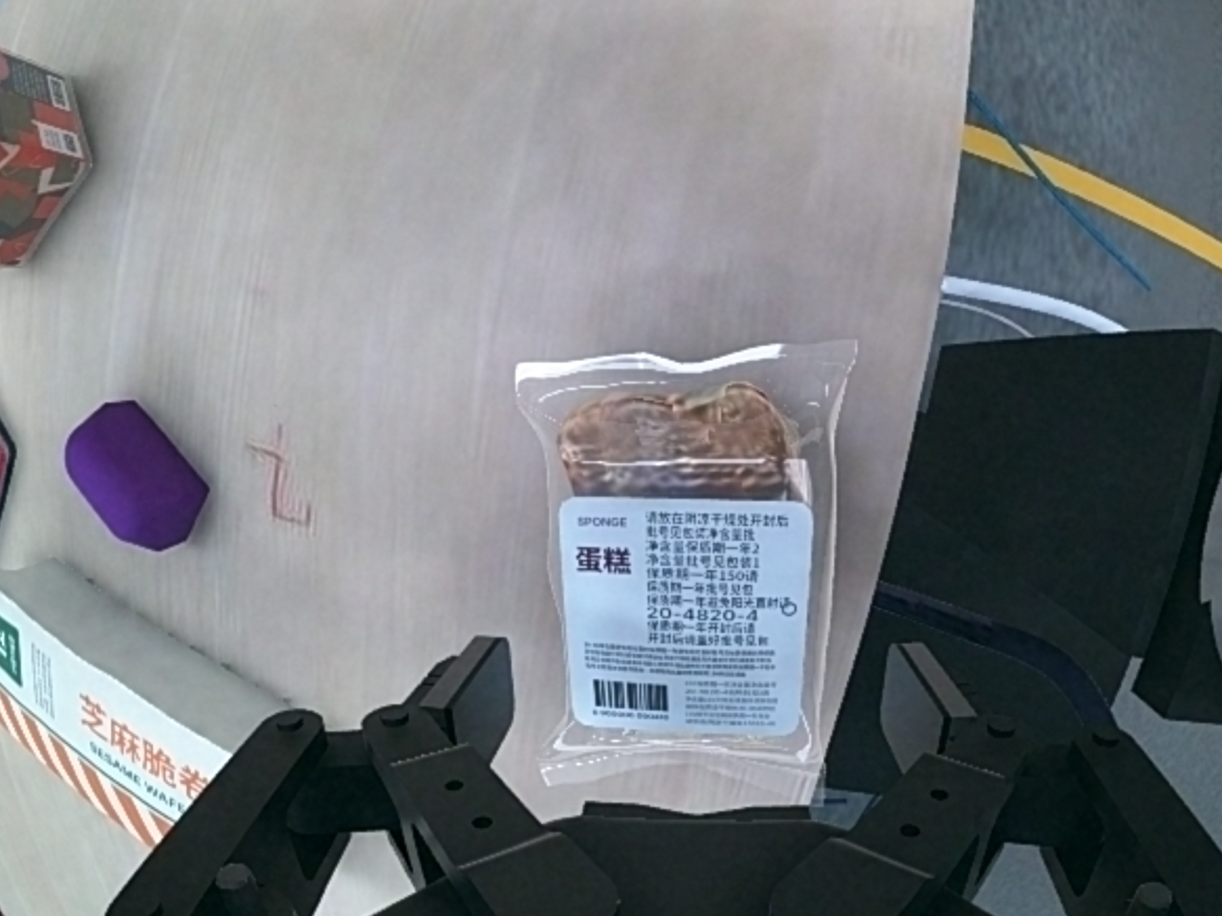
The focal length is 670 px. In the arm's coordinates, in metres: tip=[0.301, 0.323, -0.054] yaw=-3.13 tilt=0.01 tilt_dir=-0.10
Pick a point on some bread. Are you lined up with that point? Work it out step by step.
Bread: at (652, 569)
Going straight down, the gripper lands at: (700, 628)
Gap right in the picture ≈ -0.013 m
Gap up in the picture ≈ 0.017 m
Picture right, in the arm's axes = (cos(yaw), sin(yaw)) = (cos(-3.13), sin(-3.13)) = (-1.000, -0.012)
Picture up, in the arm's axes = (-sin(yaw), cos(yaw)) = (0.012, -1.000)
Move = gap right × picture right + gap up × picture up = -0.013 × (-1.000, -0.012) + 0.017 × (0.012, -1.000) = (0.013, -0.017) m
New position = tip + move = (0.301, 0.323) + (0.013, -0.017) = (0.314, 0.306) m
Distance to move = √(0.013² + (-0.017)²) = 0.021 m
Lined up (within 0.02 m)? 0.021 ≥ 0.02, so no
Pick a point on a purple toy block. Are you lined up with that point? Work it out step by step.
Purple toy block: at (131, 493)
Going straight down, the gripper lands at: (700, 628)
Gap right in the picture ≈ -0.214 m
Gap up in the picture ≈ 0.034 m
Picture right, in the arm's axes = (cos(yaw), sin(yaw)) = (cos(-3.13), sin(-3.13)) = (-1.000, -0.012)
Picture up, in the arm's axes = (-sin(yaw), cos(yaw)) = (0.012, -1.000)
Move = gap right × picture right + gap up × picture up = -0.214 × (-1.000, -0.012) + 0.034 × (0.012, -1.000) = (0.214, -0.031) m
New position = tip + move = (0.301, 0.323) + (0.214, -0.031) = (0.515, 0.292) m
Distance to move = √(0.214² + (-0.031)²) = 0.216 m
Lined up (within 0.02 m)? 0.216 ≥ 0.02, so no
